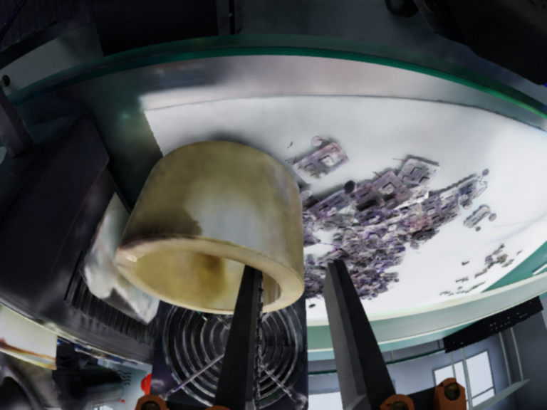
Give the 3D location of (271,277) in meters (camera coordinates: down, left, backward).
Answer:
(0.040, 0.001, -0.133)

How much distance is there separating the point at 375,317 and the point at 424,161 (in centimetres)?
32.0

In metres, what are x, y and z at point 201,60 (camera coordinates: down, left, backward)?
(-0.055, 0.027, -0.082)

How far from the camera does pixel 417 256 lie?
0.197 metres

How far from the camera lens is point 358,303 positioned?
88mm

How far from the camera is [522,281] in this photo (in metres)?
0.347

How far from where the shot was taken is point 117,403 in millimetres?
143

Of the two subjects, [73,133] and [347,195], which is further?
[347,195]

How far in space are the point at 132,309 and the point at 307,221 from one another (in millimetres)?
116

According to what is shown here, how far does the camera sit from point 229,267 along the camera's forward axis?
0.155m

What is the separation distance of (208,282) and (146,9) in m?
0.395

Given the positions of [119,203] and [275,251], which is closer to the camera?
[275,251]

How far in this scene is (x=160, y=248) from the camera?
8.2cm

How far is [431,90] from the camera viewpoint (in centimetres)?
8.7

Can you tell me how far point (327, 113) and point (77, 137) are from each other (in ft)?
0.358

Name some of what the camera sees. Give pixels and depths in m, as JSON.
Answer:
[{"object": "beige hollow cylinder", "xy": [187, 203], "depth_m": 0.083}, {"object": "circuit board", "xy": [413, 170], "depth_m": 0.117}]

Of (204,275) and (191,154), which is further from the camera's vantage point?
(204,275)

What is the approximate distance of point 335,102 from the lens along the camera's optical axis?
9.4cm
